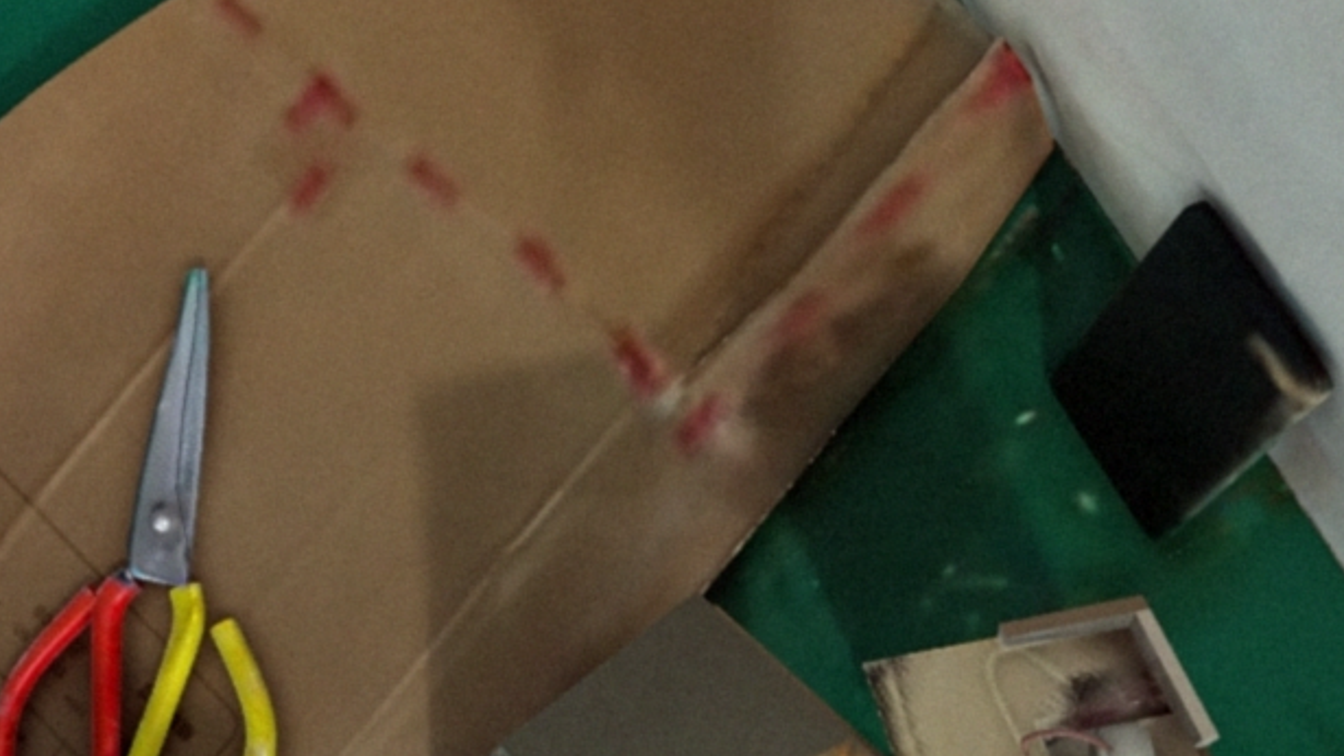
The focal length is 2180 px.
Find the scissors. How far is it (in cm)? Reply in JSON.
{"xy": [167, 481], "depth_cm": 86.7}
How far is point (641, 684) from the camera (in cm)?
65.5
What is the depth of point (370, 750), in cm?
83.7
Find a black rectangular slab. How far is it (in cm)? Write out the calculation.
Pixel: (1157, 365)
Edges: (1112, 296), (1257, 458)
Apparent size = sqrt((1257 - 1112)^2 + (458 - 296)^2) = 217 px
Real size ≈ 8.1 cm
Distance from the camera = focal length * real size / apparent size = 2180 * 8.1 / 217 = 81.4 cm
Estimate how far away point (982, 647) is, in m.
0.66
